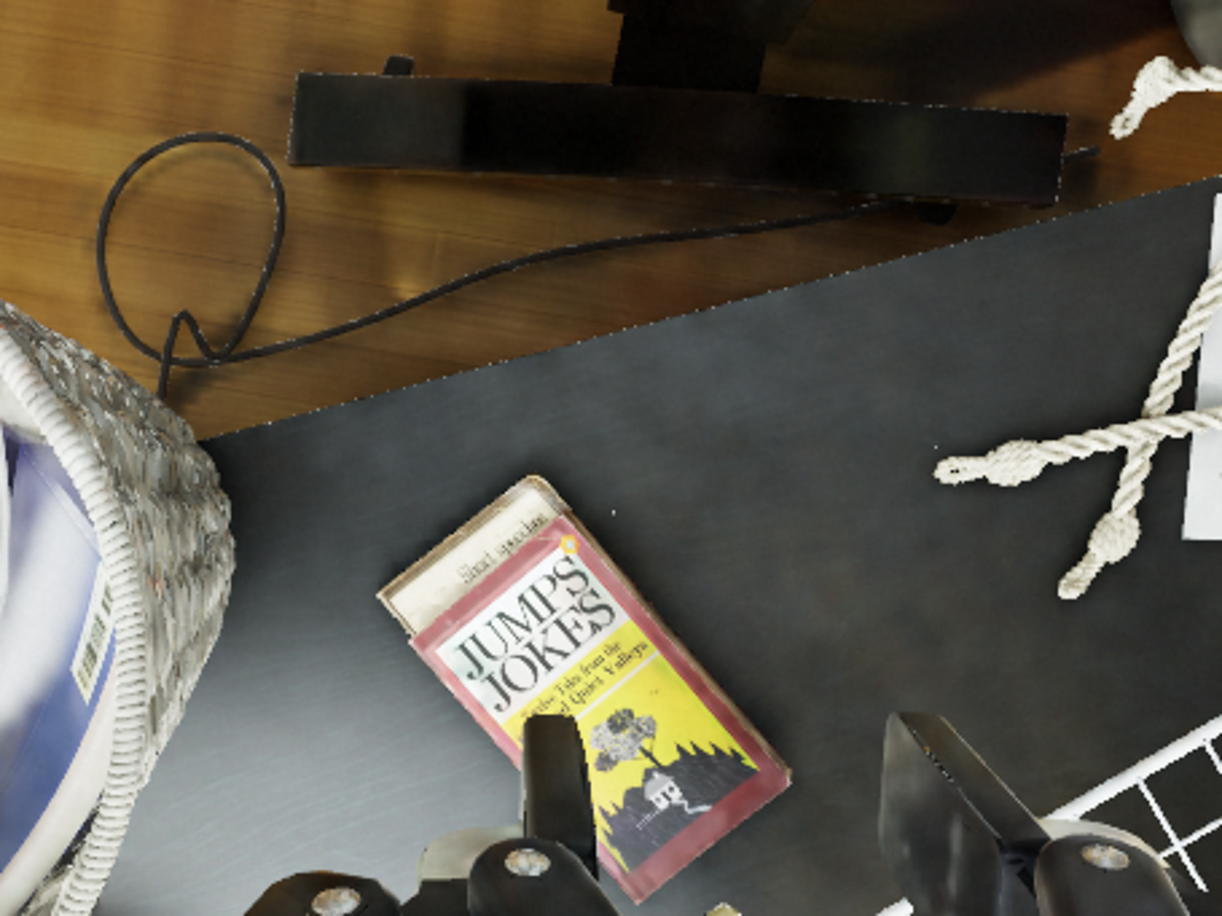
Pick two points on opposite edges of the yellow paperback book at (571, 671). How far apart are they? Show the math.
Actual size ~ 17.8 cm
Edge pixels: (489, 574), (716, 842)
Size in the image = sqrt((716 - 489)**2 + (842 - 574)**2) = 351 px
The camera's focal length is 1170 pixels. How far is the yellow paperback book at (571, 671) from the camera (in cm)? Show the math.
Depth = focal length * actual size / size in the image = 1170 * 17.8 / 351 = 59.3 cm
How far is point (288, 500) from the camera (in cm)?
61.4
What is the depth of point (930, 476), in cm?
61.0
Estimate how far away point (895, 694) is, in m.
0.618
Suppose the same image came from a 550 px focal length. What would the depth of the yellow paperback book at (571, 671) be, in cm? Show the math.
Depth = focal length * actual size / size in the image = 550 * 17.8 / 351 = 27.9 cm
